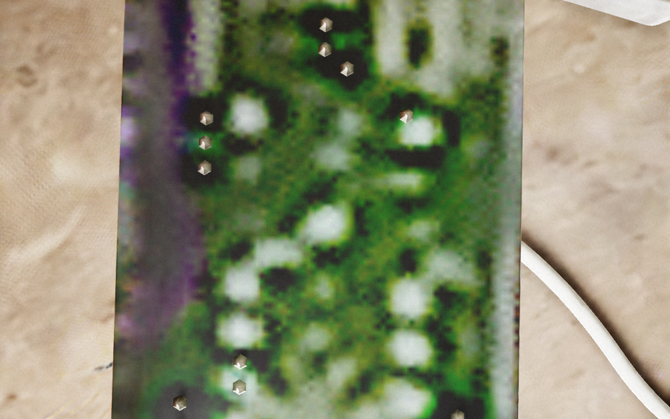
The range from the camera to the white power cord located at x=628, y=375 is 13.5 in.
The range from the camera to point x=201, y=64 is 3.3 in.
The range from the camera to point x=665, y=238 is 13.7 in.
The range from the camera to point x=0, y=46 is 13.9 in.
